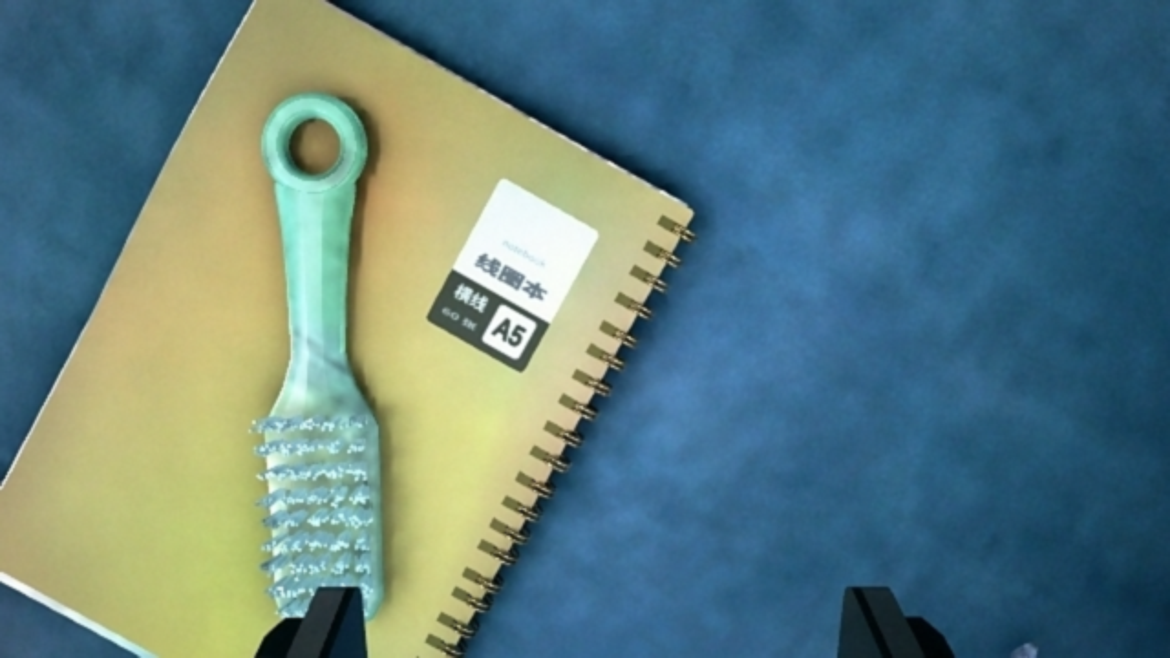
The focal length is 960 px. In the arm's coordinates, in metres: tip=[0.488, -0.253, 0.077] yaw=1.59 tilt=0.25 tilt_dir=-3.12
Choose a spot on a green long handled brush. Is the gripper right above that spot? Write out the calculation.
Green long handled brush: at (326, 541)
Going straight down, the gripper lands at: (594, 450)
Gap right in the picture ≈ -0.080 m
Gap up in the picture ≈ -0.022 m
Picture right, in the arm's axes = (cos(yaw), sin(yaw)) = (cos(1.59), sin(1.59)) = (-0.019, 1.000)
Picture up, in the arm's axes = (-sin(yaw), cos(yaw)) = (-1.000, -0.019)
Move = gap right × picture right + gap up × picture up = -0.080 × (-0.019, 1.000) + (-0.022) × (-1.000, -0.019) = (0.024, -0.080) m
Target = tip + move = (0.488, -0.253) + (0.024, -0.080) = (0.512, -0.333) m
Distance to move = √(0.024² + (-0.080)²) = 0.084 m
Lined up (within 0.02 m)? 0.084 ≥ 0.02, so no
